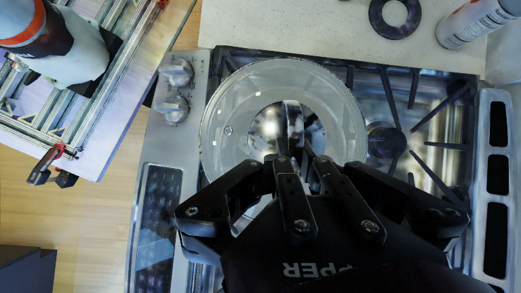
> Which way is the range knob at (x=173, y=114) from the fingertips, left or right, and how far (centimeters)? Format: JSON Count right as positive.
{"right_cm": -18.2}
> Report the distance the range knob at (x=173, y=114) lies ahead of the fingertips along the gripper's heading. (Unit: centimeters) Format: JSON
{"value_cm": 20.5}
